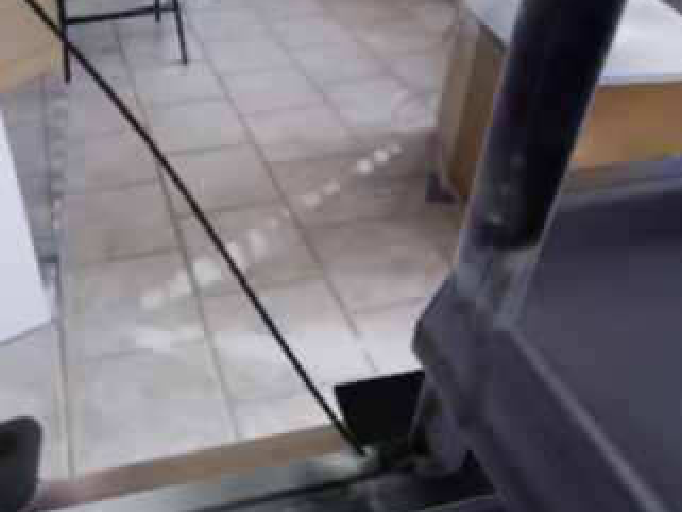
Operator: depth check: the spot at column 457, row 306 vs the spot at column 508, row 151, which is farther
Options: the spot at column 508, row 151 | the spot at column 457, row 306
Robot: the spot at column 457, row 306
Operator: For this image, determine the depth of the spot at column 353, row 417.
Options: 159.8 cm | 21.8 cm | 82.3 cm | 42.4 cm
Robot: 42.4 cm
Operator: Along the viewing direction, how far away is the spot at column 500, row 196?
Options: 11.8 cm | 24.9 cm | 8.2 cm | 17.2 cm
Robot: 24.9 cm
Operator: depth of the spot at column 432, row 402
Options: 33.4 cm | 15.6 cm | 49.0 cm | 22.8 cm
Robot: 33.4 cm
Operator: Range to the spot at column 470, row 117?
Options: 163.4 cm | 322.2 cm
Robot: 163.4 cm
